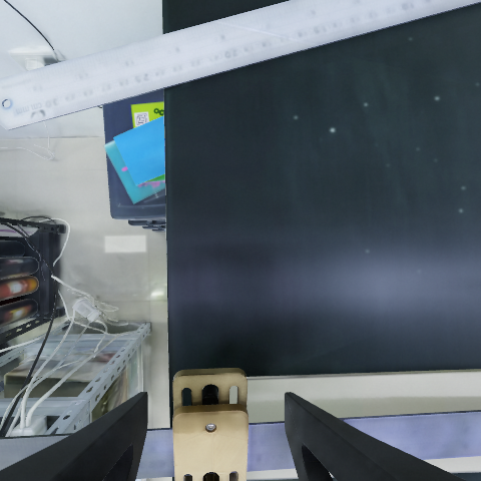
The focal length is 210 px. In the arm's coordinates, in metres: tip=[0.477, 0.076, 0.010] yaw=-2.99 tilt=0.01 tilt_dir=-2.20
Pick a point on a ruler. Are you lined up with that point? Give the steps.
Ruler: pixel (192, 44)
Spot straight below the gripper: (215, 384)
Offset right in the image ≈ -0.012 m
Offset up in the image ≈ 0.170 m
Image right, in the arm's axes = (cos(yaw), sin(yaw)) = (cos(-2.99), sin(-2.99)) = (-0.989, -0.151)
Image up, in the arm's axes = (-sin(yaw), cos(yaw)) = (0.151, -0.989)
Move = offset right * image right + offset up * image up = -0.012 * (-0.989, -0.151) + 0.170 * (0.151, -0.989) = (0.038, -0.166) m
Goal = tip + move = (0.477, 0.076) + (0.038, -0.166) = (0.515, -0.090) m
Length of the move = sqrt(0.038^2 + (-0.166)^2) = 0.170 m
Lined up (within 0.02 m)? 0.170 >= 0.02, so no
